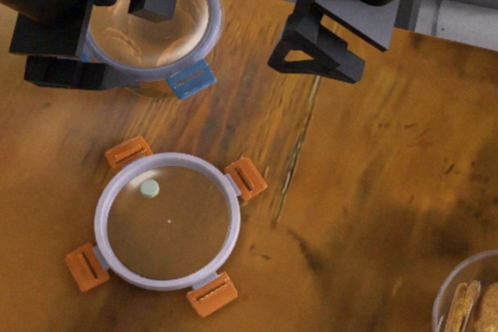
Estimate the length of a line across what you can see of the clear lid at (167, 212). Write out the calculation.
Physical size ≈ 11.9 cm
Endpoints: (151, 289), (181, 153)
Apparent size = √((181 - 151)² + (289 - 153)²) = 139 px
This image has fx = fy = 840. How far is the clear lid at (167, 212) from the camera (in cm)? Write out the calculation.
Depth = focal length · physical size / apparent size = 840 · 11.9 / 139 = 71.9 cm
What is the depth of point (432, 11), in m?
1.29
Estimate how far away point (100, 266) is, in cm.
67.9
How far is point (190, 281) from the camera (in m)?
0.67
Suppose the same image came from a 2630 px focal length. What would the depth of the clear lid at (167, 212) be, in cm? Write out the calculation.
Depth = focal length · physical size / apparent size = 2630 · 11.9 / 139 = 225.2 cm
